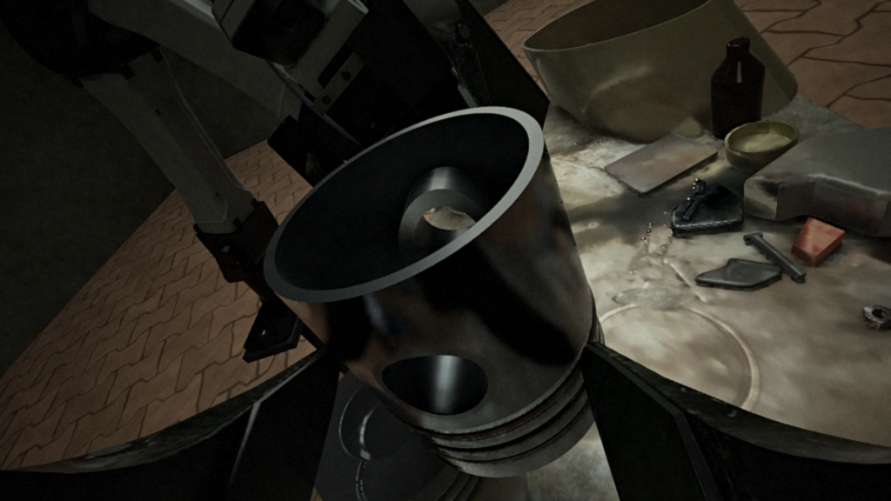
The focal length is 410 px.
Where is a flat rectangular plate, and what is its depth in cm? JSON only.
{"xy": [668, 151], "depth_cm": 48.8}
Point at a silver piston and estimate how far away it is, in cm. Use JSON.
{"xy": [443, 360], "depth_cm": 15.6}
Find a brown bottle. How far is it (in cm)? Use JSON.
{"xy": [739, 83], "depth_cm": 42.1}
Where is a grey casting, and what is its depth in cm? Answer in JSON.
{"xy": [804, 180], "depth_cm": 33.8}
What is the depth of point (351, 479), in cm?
22.5
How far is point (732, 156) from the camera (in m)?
0.432
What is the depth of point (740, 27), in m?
0.480
